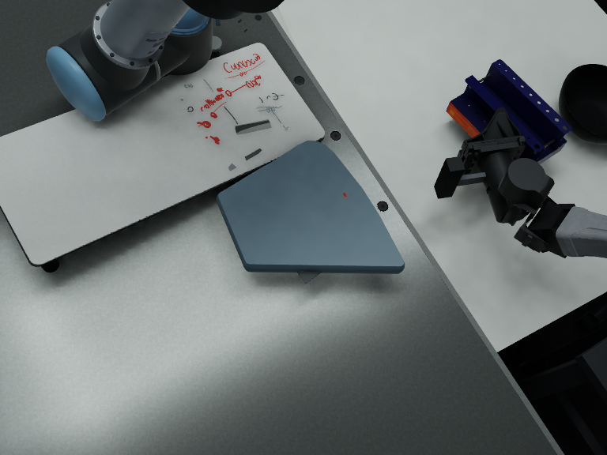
Tell me: the small whiteboard at pixel (x=110, y=158) or the surface at (x=356, y=59), which is nearer the camera?
the small whiteboard at pixel (x=110, y=158)

I need to know: is the surface at (x=403, y=79) nearer the camera than the surface at (x=202, y=343) is? Answer yes or no.
no

Is it more than 2 m from the camera to the surface at (x=270, y=100)? Answer yes or no.
no

What depth does the camera see the surface at (x=62, y=48) at? In meters, please.
0.926 m

Depth of the surface at (x=186, y=84) from the viewer? In meters, please.
1.042 m

Tell me the distance between the camera and the surface at (x=411, y=272). In meters, please.
1.011 m

For the log: distance between the surface at (x=403, y=79) and the small whiteboard at pixel (x=110, y=158)? In meters, please.
0.648 m

